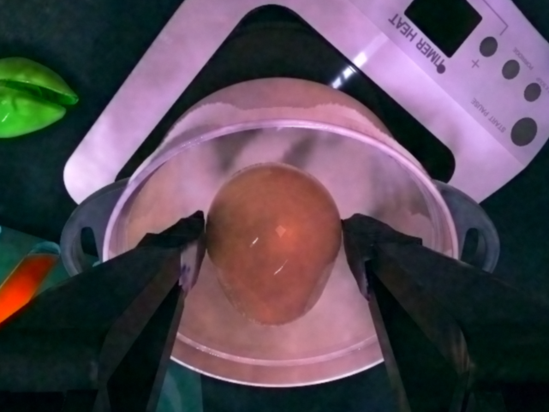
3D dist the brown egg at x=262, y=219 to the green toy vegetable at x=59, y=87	12 cm
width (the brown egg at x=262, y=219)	4 cm
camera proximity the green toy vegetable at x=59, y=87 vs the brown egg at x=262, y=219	the brown egg
